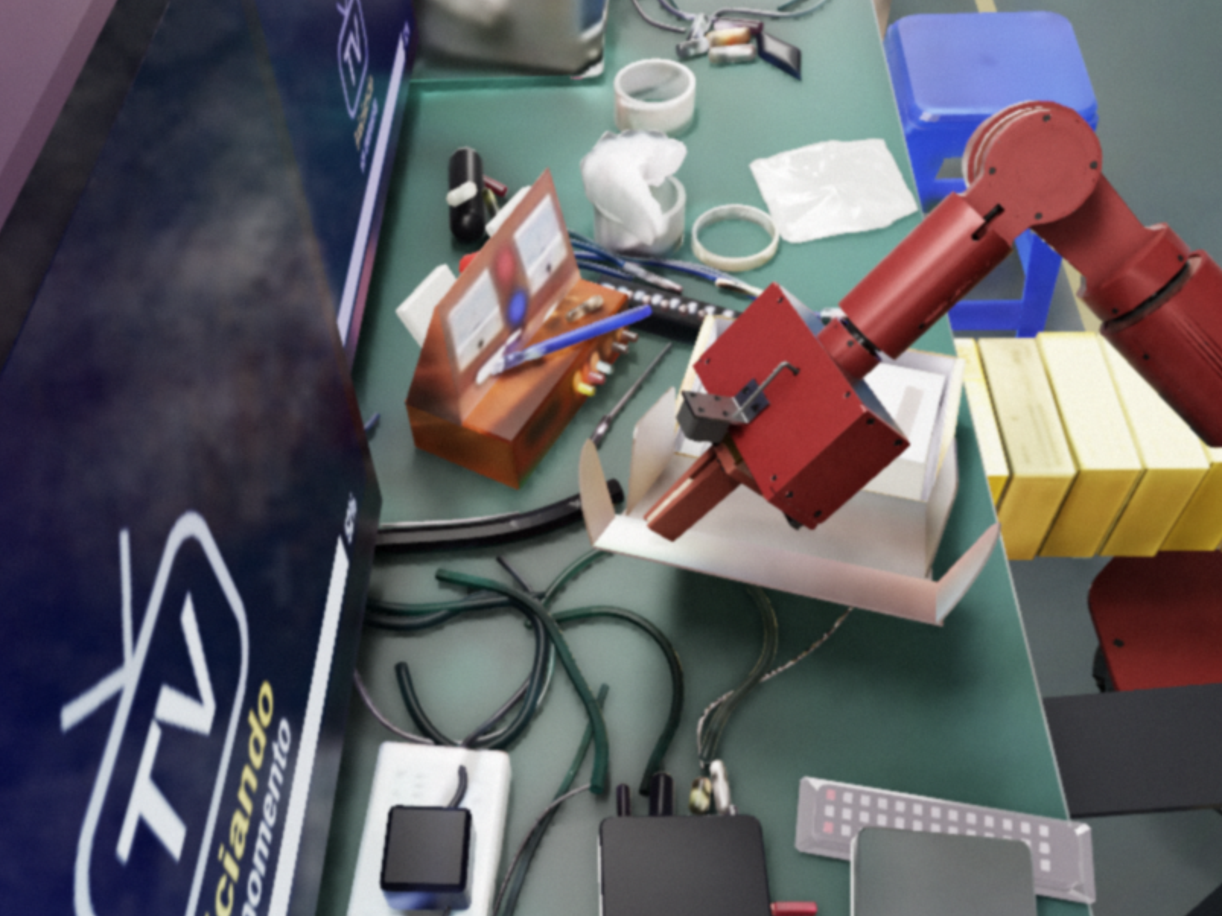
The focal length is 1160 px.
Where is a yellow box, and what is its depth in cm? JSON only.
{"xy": [1037, 414], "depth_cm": 135.0}
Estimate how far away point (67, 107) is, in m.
0.390
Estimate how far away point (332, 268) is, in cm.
92.5
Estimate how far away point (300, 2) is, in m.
0.829
